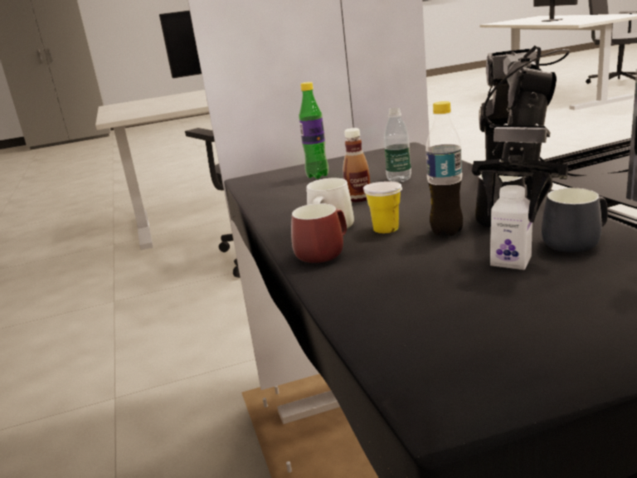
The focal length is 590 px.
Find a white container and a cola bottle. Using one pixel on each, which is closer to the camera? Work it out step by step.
White container: pixel (504, 221), depth ~ 92.6 cm
Cola bottle: pixel (444, 131), depth ~ 103.2 cm
Depths: 92.6 < 103.2
Answer: white container
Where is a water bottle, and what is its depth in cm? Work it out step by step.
Location: (403, 172)
Edge pixels: (394, 107), (399, 181)
Span in the image = sqrt((399 - 394)**2 + (181 - 107)**2) = 74 px
Actual span ~ 17.6 cm
Depth = focal length * actual span / span in the image = 590 * 17.6 / 74 = 140.3 cm
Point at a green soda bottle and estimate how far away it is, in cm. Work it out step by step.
Location: (309, 139)
Edge pixels: (306, 82), (317, 178)
Span in the image = sqrt((317 - 306)**2 + (178 - 82)**2) = 97 px
Actual span ~ 24.4 cm
Depth = focal length * actual span / span in the image = 590 * 24.4 / 97 = 148.4 cm
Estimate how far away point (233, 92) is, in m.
1.60
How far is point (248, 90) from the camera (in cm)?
161.3
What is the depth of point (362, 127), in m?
1.75
